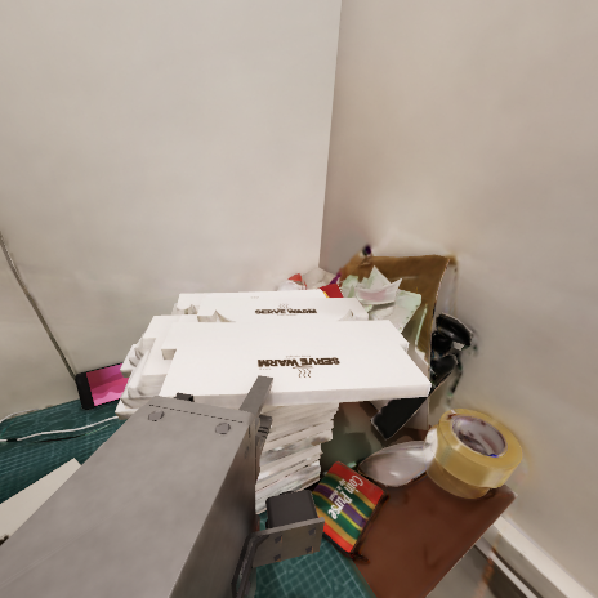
So is the yellow tape roll at (507, 447) further from the camera than 65 centimetres, would you say? Yes or no?
Answer: no
Depth to the striped colourful pouch at (343, 490), please. (in centimetres) Answer in a sentence.
Answer: Looking through the camera, the striped colourful pouch at (343, 490) is about 39.8 centimetres away.
What's the range from the camera to point (583, 77), in centimetres? Tell me briefly.
Answer: Point (583, 77) has a depth from the camera of 34.5 centimetres.
What is the direct line distance between the yellow tape roll at (507, 447) and the striped colourful pouch at (343, 490), in centimetres? Answer in a sentence.
Answer: Measured in 3D, the distance from the yellow tape roll at (507, 447) to the striped colourful pouch at (343, 490) is 25.9 centimetres.
